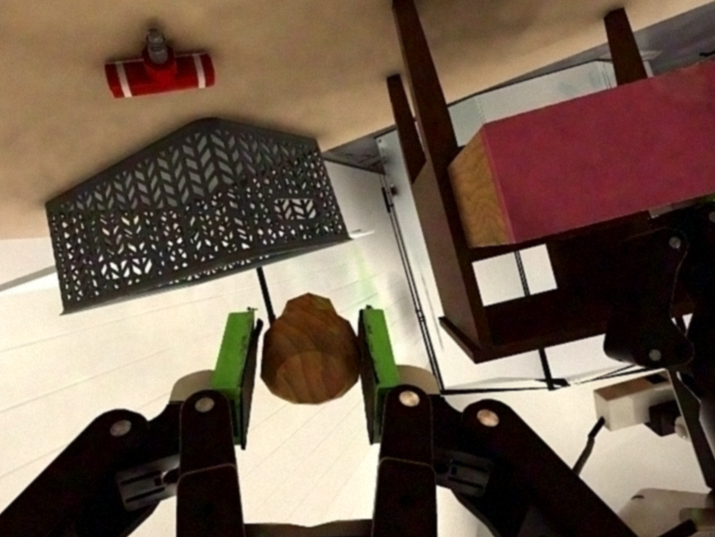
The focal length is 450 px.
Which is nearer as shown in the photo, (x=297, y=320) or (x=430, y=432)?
(x=430, y=432)

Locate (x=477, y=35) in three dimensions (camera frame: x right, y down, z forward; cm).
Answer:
(10.0, -19.5, 37.4)

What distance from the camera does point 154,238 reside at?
639 mm

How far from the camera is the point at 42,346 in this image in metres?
1.623

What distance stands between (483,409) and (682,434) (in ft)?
0.736

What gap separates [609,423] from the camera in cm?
29.2

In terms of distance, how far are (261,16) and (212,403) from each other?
0.239 meters

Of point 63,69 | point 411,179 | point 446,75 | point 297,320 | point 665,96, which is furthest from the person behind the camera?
point 446,75

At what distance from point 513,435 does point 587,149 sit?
13.3cm

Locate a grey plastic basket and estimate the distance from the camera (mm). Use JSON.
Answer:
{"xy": [255, 153], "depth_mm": 424}

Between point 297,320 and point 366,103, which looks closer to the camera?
point 297,320

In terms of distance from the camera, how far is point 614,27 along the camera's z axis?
398 mm

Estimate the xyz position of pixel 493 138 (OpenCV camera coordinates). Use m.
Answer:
(0.057, -0.055, 0.189)

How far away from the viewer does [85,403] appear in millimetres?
1725

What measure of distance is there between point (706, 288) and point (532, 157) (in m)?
0.102

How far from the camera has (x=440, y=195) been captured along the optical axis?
28.1 cm

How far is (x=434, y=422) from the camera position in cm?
11.8

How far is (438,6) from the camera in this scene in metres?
0.308
